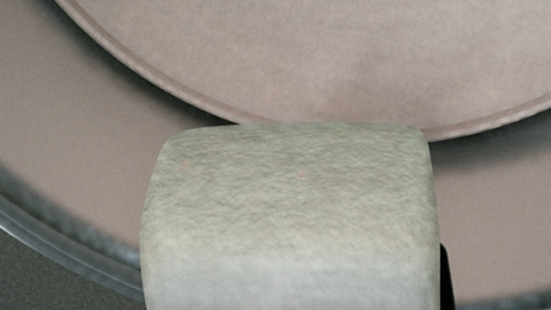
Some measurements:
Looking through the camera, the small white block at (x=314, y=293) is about 10.2 cm away.
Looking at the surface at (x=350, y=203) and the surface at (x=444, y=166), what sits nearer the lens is the surface at (x=350, y=203).
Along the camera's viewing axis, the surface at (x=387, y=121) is 26.8 cm out.
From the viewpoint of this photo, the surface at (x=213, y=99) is 26.3 cm away.
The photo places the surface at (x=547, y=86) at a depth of 25.8 cm.
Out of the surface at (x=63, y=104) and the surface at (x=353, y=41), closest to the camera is the surface at (x=63, y=104).
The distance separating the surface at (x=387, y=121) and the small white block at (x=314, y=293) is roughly 17.0 cm.
